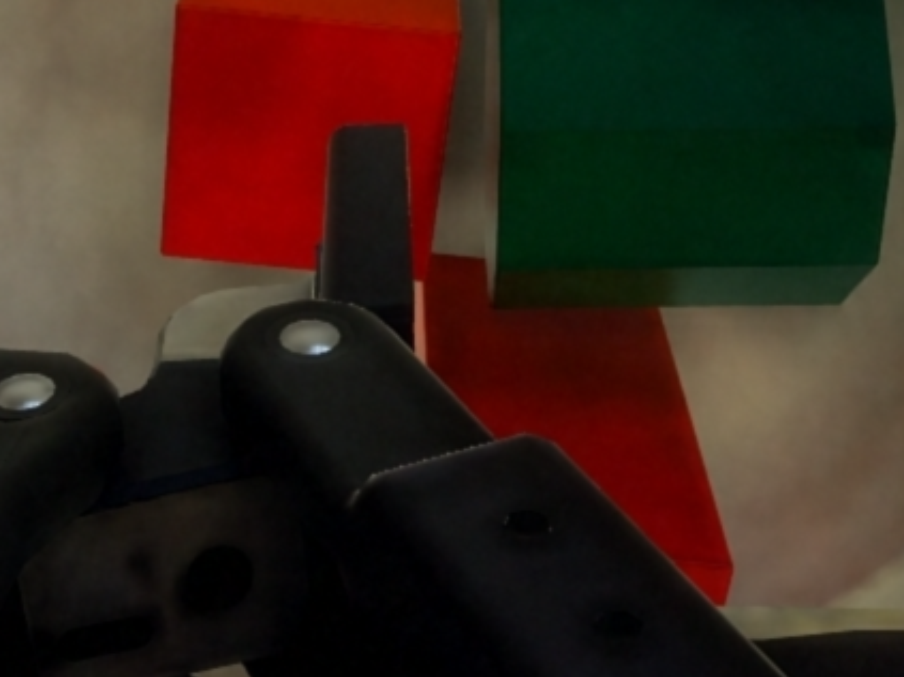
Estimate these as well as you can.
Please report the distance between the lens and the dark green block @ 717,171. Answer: 18 centimeters.
